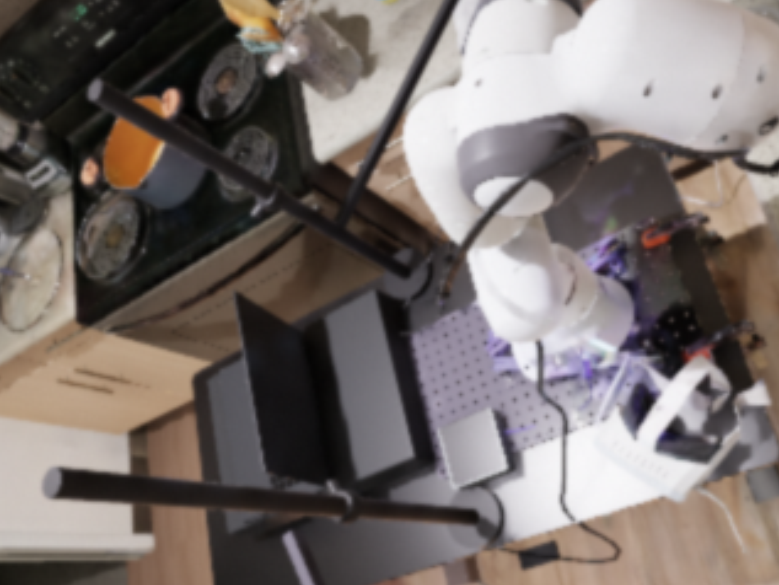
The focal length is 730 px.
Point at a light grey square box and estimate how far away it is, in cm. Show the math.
Position in the image: (485, 448)
Opposite edges: (465, 415), (485, 481)
Apparent size = sqrt((485 - 465)**2 + (481 - 415)**2) = 69 px
Real size ~ 12.4 cm
Depth = focal length * real size / apparent size = 730 * 12.4 / 69 = 131.2 cm
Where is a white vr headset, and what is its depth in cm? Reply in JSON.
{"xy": [667, 455], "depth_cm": 108.9}
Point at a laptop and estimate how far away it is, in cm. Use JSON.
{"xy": [283, 448], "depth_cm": 126.1}
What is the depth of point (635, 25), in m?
0.53
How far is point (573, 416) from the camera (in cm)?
125.0
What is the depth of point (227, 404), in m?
1.55
